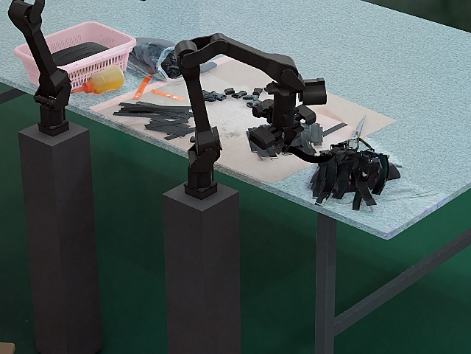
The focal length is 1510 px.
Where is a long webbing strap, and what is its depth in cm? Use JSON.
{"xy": [165, 116], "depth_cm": 429.4}
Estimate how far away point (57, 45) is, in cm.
458.5
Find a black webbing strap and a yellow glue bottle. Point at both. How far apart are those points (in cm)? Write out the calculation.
Black webbing strap: at (160, 124), depth ≈ 424.0 cm
Yellow glue bottle: at (101, 82), depth ≈ 440.3 cm
Offset in the image plane ≈ 22.0 cm
Depth offset = 440.3 - 424.0 = 16.3 cm
Total distance = sqrt(offset in the image plane^2 + depth offset^2) = sqrt(22.0^2 + 16.3^2) = 27.4 cm
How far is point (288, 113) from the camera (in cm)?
380.6
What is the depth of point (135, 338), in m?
4.627
